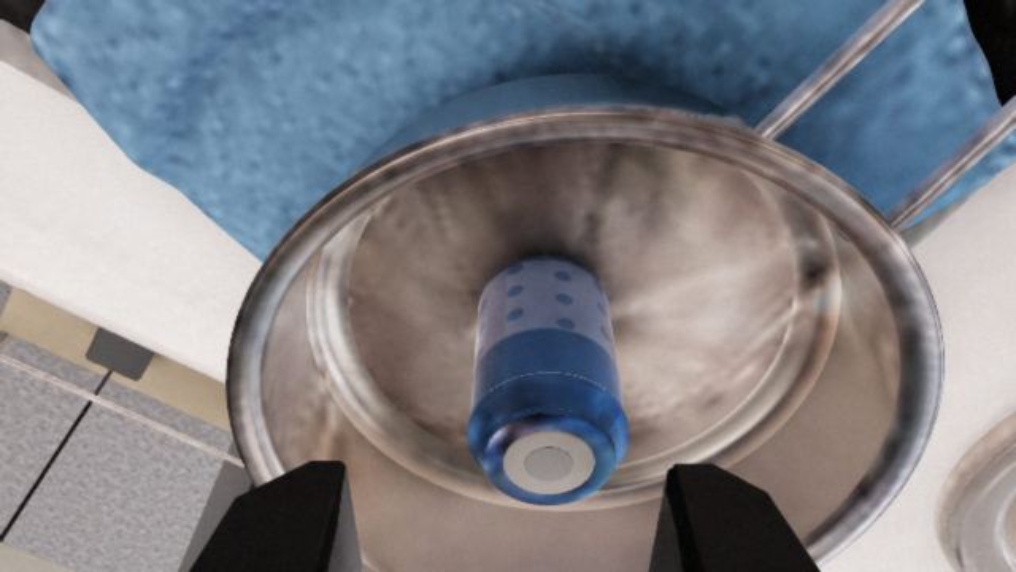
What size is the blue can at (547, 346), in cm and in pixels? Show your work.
Physical size ~ 3.8 cm
Opposite edges: (547, 256), (547, 504)
Size in the image = 504 - 256 = 248 px
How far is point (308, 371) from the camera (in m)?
0.13
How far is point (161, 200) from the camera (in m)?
0.14
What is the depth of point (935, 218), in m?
0.13
